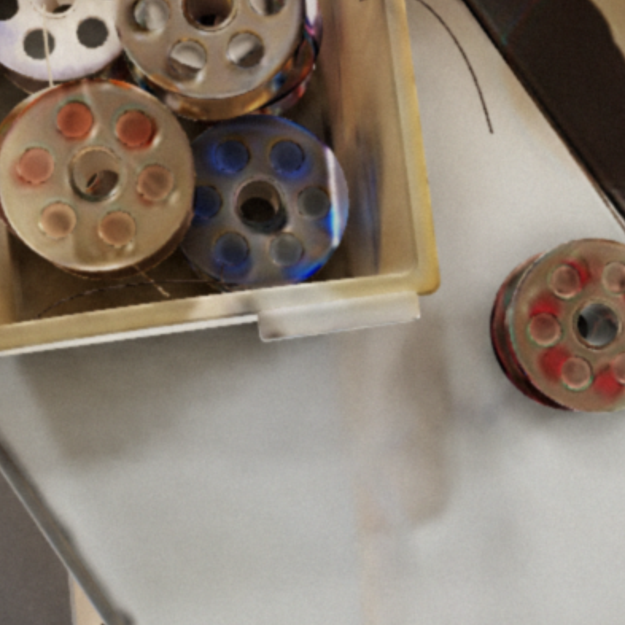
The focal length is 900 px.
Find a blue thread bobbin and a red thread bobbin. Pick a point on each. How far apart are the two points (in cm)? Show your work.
Blue thread bobbin: pixel (252, 153), depth ≈ 13.0 cm
Red thread bobbin: pixel (616, 280), depth ≈ 13.5 cm
Gap in the image plane ≈ 5.8 cm
Depth gap = 13.5 − 13.0 = 0.5 cm
Distance = √(gap in the image plane² + depth gap²) = √(5.8² + 0.5²) = 5.8 cm
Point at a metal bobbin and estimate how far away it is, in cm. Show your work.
Pixel: (193, 88)
Edges: (112, 16), (305, 16)
Apparent size = 305 − 112 = 193 px
Actual size ≈ 2.6 cm
Distance from the camera = focal length × actual size / apparent size = 900 × 2.6 / 193 = 12.1 cm
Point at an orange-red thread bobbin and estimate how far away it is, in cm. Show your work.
Pixel: (145, 188)
Edges: (97, 78), (97, 279)
Apparent size = 279 − 78 = 201 px
Actual size ≈ 2.8 cm
Distance from the camera = focal length × actual size / apparent size = 900 × 2.8 / 201 = 12.5 cm
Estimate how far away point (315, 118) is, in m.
0.143
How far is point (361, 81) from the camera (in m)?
0.119
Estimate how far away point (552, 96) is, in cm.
14.8
